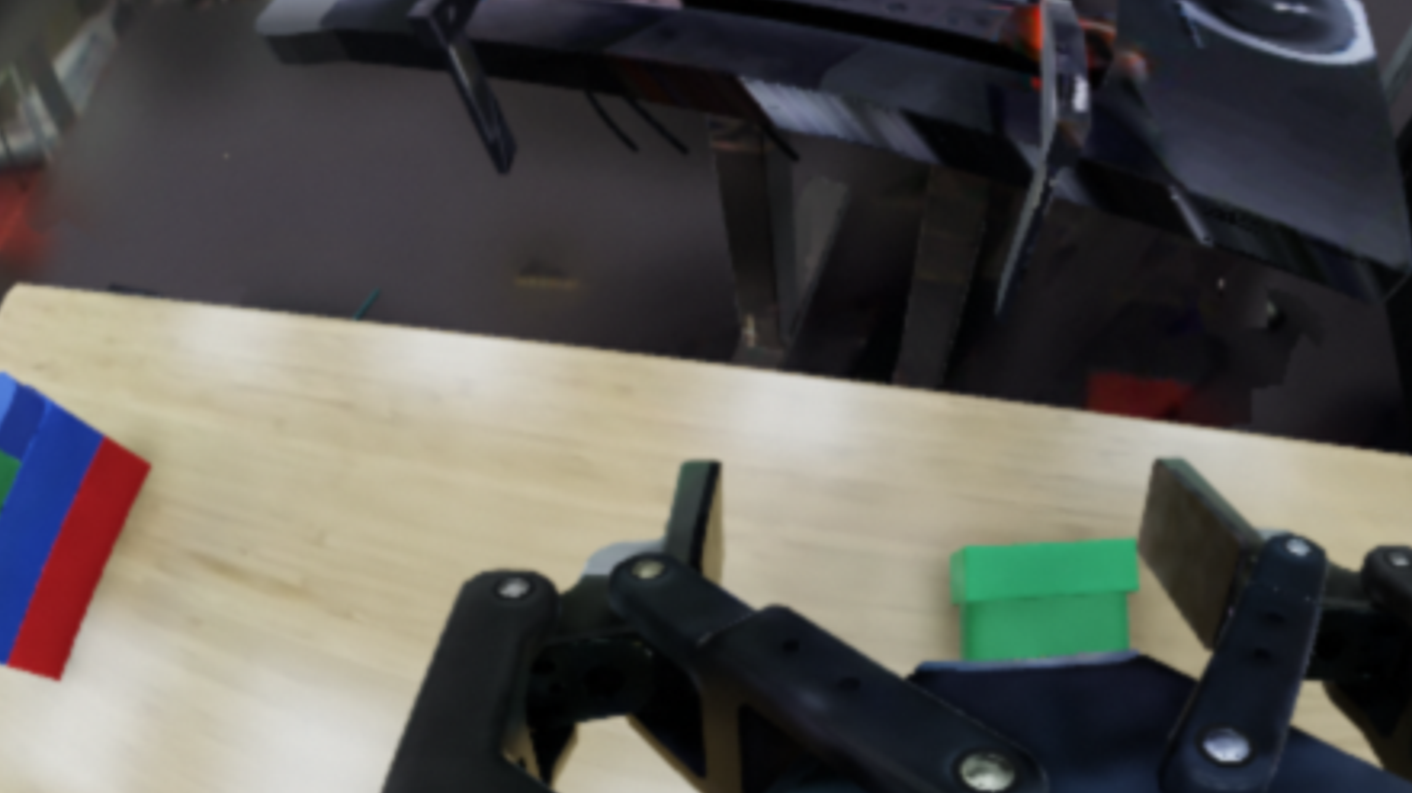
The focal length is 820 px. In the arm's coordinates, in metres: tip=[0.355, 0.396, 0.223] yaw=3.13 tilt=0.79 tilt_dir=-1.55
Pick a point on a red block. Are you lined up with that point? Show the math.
Red block: pixel (85, 547)
Where the gripper would land if it went straight down: (883, 608)
Gap right in the picture: about -0.374 m
Gap up in the picture: about 0.001 m
Picture right, in the arm's axes = (cos(yaw), sin(yaw)) = (cos(3.13), sin(3.13)) = (-1.000, 0.012)
Picture up, in the arm's axes = (-sin(yaw), cos(yaw)) = (-0.012, -1.000)
Move = gap right * picture right + gap up * picture up = -0.374 * (-1.000, 0.012) + 0.001 * (-0.012, -1.000) = (0.374, -0.005) m
Goal = tip + move = (0.355, 0.396) + (0.374, -0.005) = (0.729, 0.391) m
Length of the move = sqrt(0.374^2 + (-0.005)^2) = 0.374 m
Lined up (within 0.02 m)? 0.374 >= 0.02, so no
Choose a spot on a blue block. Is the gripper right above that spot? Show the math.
Blue block: pixel (33, 521)
Where the gripper would land if it went straight down: (883, 608)
Gap right in the picture: about -0.374 m
Gap up in the picture: about 0.002 m
Picture right, in the arm's axes = (cos(yaw), sin(yaw)) = (cos(3.13), sin(3.13)) = (-1.000, 0.012)
Picture up, in the arm's axes = (-sin(yaw), cos(yaw)) = (-0.012, -1.000)
Move = gap right * picture right + gap up * picture up = -0.374 * (-1.000, 0.012) + 0.002 * (-0.012, -1.000) = (0.374, -0.006) m
Goal = tip + move = (0.355, 0.396) + (0.374, -0.006) = (0.729, 0.390) m
Length of the move = sqrt(0.374^2 + (-0.006)^2) = 0.374 m
Lined up (within 0.02 m)? 0.374 >= 0.02, so no
